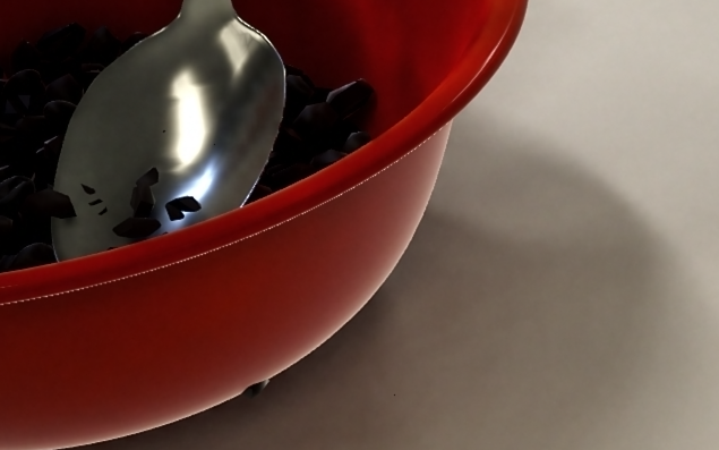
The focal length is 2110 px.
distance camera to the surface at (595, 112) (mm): 406
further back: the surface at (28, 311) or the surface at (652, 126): surface at (652, 126)
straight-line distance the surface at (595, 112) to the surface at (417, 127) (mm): 115
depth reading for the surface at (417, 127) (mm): 297
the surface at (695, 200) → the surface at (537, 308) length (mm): 42
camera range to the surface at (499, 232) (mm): 373
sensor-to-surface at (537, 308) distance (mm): 352
